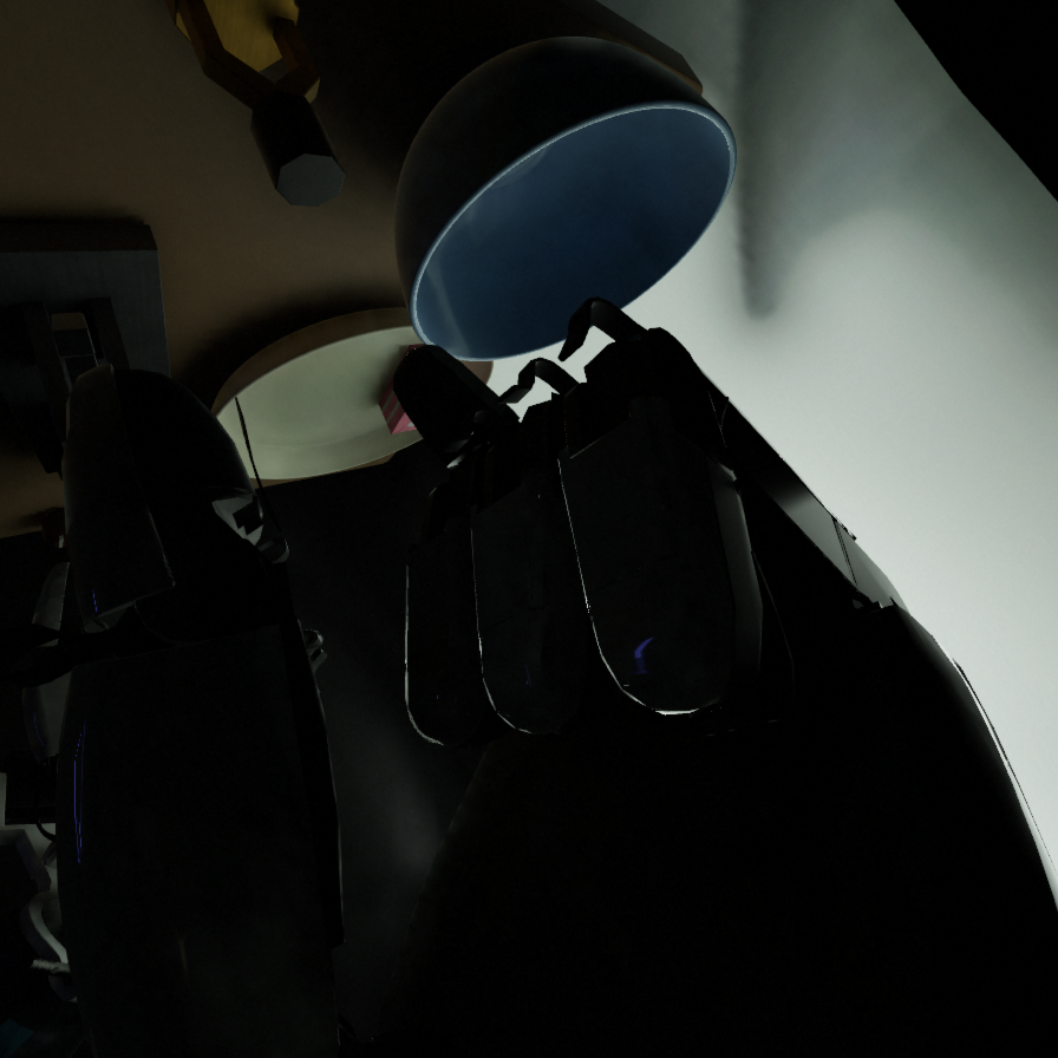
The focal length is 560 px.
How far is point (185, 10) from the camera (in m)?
0.141
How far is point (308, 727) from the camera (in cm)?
7.2
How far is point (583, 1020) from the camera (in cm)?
6.0
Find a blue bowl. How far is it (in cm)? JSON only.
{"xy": [487, 195], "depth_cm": 28.0}
